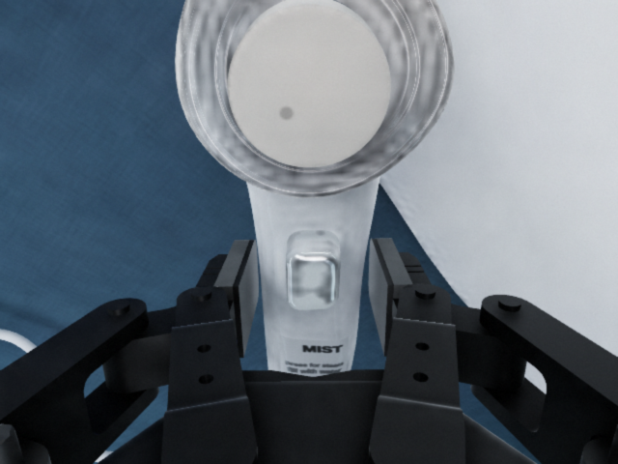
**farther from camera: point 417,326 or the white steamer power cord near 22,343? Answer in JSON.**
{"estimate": "white steamer power cord near 22,343"}

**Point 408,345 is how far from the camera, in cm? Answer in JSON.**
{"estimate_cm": 8.5}

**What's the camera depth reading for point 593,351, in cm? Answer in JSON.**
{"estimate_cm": 9.1}

